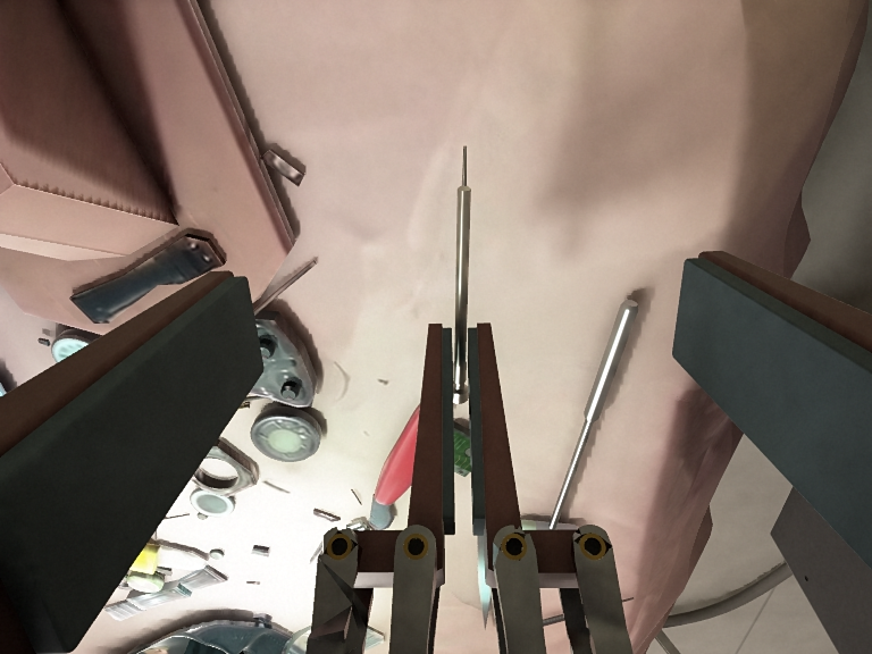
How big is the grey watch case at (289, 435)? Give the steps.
Physical size: about 3.2 cm
Endpoints: (253, 423), (318, 445)
Apparent size = sqrt((318 - 253)^2 + (445 - 423)^2) = 69 px
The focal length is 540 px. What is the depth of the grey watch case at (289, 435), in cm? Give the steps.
Depth = focal length * physical size / apparent size = 540 * 3.2 / 69 = 25.0 cm
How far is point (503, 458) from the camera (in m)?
0.144
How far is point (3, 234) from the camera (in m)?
0.157
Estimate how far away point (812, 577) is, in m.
0.461
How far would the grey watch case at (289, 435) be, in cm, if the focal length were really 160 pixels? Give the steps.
Depth = focal length * physical size / apparent size = 160 * 3.2 / 69 = 7.4 cm
